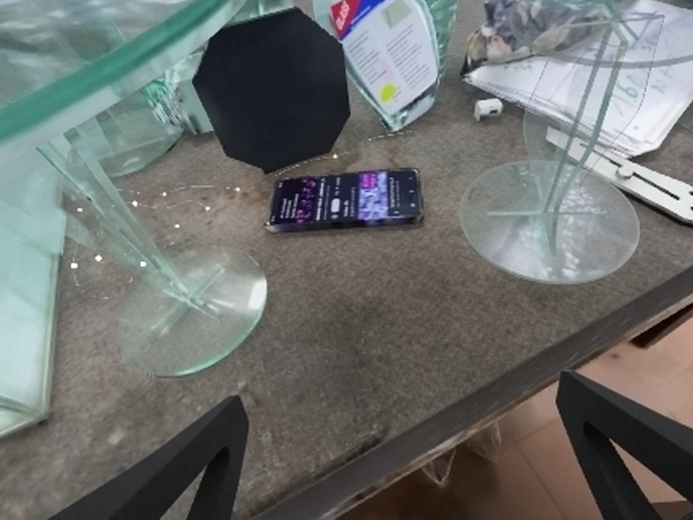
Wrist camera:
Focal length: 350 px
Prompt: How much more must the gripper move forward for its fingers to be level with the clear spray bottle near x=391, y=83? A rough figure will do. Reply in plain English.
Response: 36 cm forward.

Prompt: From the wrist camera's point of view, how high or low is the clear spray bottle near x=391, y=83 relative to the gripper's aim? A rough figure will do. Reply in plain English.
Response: 10 cm up.

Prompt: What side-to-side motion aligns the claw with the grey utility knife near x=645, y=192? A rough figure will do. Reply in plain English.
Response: 24 cm to the right or so.

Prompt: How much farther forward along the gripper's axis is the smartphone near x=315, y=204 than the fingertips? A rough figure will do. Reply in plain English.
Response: 26 cm in the pointing direction.

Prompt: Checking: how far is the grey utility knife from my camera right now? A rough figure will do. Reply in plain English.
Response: Maybe 31 cm.

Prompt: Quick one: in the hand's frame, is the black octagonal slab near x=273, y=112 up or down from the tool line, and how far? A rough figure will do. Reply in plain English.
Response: Shift 7 cm up.

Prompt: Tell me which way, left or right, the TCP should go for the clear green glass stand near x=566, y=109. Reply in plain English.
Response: Easy: right.

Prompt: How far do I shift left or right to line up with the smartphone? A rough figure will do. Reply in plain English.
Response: Approximately 6 cm to the left.

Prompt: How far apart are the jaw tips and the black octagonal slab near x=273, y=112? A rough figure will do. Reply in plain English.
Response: approx 33 cm

